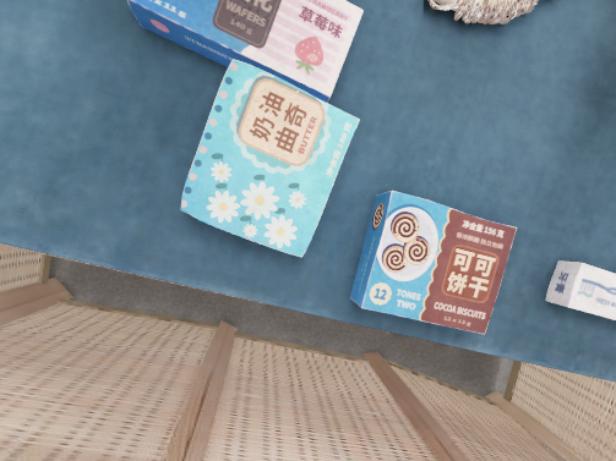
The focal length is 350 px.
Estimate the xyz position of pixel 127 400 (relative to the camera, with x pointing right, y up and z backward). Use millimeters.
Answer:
(-310, -299, -589)

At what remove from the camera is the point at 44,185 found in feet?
1.296

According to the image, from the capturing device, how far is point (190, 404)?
606 millimetres

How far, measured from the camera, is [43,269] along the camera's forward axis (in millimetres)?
1000

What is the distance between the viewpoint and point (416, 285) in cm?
39.0

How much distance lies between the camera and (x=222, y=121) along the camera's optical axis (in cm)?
36.6

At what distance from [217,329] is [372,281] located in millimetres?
775

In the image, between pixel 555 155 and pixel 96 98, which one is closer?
pixel 96 98

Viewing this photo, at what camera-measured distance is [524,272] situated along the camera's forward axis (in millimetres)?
465

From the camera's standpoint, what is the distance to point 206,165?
1.198 ft

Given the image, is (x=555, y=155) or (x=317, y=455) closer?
(x=555, y=155)

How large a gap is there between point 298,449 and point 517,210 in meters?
0.517

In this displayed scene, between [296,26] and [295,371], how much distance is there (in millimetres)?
794

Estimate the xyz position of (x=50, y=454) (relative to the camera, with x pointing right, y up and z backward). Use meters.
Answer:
(-0.331, -0.293, -0.436)

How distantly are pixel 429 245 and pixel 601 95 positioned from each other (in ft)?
1.091

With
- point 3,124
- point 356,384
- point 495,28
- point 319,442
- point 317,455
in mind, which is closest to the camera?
point 3,124

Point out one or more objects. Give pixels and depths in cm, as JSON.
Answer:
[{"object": "white toothpaste box", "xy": [587, 294], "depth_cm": 43.4}]

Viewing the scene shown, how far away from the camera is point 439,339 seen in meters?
0.452
